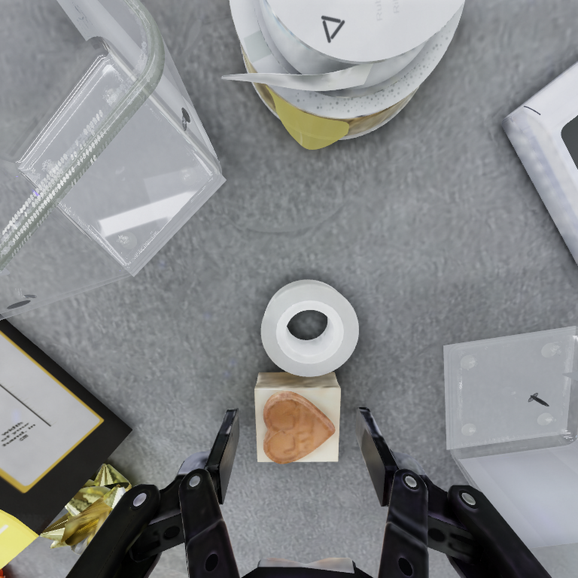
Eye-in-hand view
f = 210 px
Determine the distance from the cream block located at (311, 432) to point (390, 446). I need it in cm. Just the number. 7.2
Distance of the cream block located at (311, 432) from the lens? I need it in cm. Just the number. 12.2
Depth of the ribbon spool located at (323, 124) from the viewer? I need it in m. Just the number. 0.100
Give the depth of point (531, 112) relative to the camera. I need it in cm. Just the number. 10.0
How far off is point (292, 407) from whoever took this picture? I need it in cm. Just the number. 12.0
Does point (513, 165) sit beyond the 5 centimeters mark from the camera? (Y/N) Y
